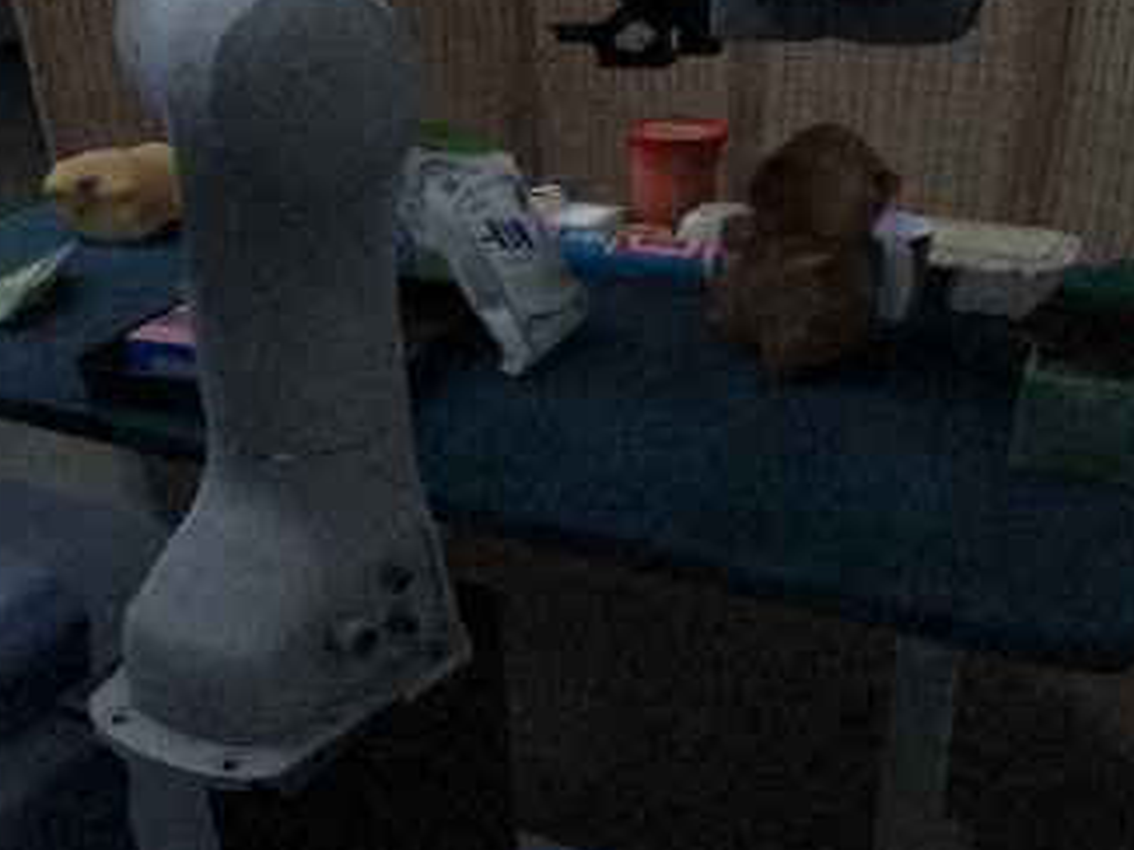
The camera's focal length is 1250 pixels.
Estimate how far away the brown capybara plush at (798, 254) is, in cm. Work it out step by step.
True size ~ 20.5 cm
Edge pixels: (771, 367), (831, 122)
Size in pixels = sqrt((831 - 771)**2 + (367 - 122)**2) = 252 px
Distance = focal length * true size / size in pixels = 1250 * 20.5 / 252 = 101.7 cm
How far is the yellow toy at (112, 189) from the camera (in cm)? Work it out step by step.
True size ~ 10.1 cm
Edge pixels: (107, 150), (119, 240)
Size in pixels = sqrt((119 - 107)**2 + (240 - 150)**2) = 91 px
Distance = focal length * true size / size in pixels = 1250 * 10.1 / 91 = 138.7 cm
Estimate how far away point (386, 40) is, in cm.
52.4
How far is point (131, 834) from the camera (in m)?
0.814
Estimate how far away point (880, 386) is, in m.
1.065
